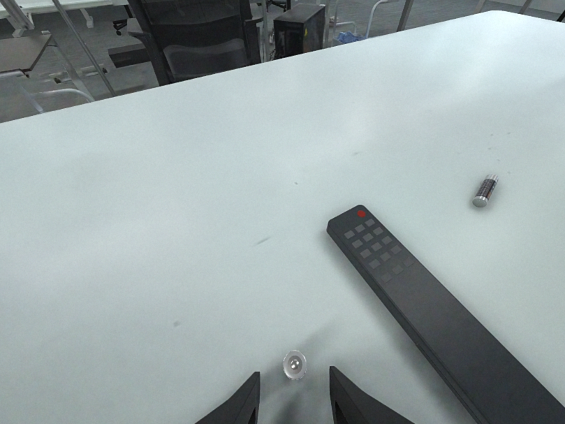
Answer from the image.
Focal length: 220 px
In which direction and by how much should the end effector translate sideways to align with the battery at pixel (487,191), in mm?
177mm to the right
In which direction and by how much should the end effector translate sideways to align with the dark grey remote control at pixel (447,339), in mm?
87mm to the right
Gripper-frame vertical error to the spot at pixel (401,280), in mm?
43mm up
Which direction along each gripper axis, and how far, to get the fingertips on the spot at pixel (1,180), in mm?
297mm to the left, 119mm up, 102mm forward
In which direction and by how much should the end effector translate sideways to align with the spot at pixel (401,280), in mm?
72mm to the right
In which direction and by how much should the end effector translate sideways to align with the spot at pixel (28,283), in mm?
192mm to the left
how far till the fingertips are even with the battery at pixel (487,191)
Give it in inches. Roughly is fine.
3in
